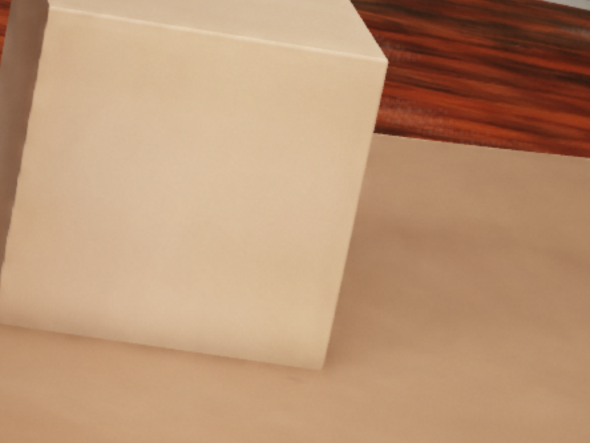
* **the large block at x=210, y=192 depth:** 55.4cm
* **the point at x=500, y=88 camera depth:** 82.4cm
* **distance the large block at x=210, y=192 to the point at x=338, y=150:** 2.4cm
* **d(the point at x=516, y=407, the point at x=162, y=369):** 6.6cm
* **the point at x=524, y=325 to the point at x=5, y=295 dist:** 11.4cm
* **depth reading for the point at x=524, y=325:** 61.7cm
